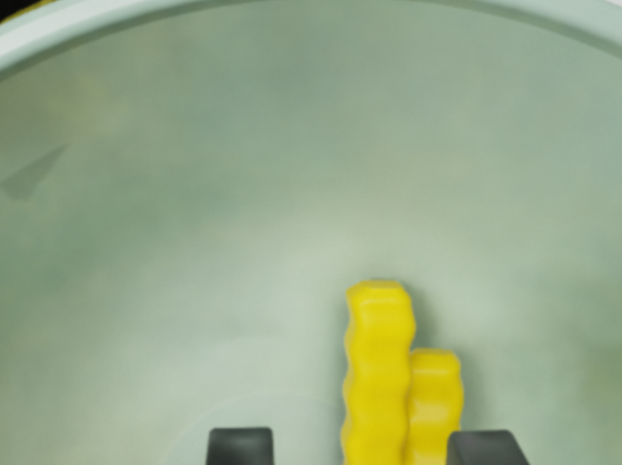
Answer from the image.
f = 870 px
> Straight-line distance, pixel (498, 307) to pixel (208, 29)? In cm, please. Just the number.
8.5
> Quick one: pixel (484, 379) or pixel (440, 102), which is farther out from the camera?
pixel (484, 379)
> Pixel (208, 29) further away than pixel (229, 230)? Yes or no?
No.
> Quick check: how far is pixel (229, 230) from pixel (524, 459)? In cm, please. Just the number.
7.6
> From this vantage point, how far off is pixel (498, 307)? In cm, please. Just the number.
16.2
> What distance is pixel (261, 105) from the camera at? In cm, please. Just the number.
12.1
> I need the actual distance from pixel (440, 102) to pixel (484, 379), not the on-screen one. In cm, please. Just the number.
6.9
